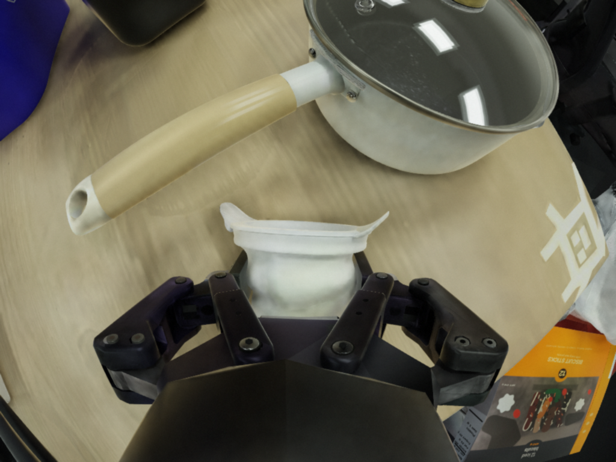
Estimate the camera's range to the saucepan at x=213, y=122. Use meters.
0.112 meters
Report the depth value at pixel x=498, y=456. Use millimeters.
285 millimeters
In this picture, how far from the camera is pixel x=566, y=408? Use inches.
11.5 inches
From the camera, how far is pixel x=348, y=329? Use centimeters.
8.3 centimeters
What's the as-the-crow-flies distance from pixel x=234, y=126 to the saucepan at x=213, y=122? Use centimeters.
0.9 centimeters
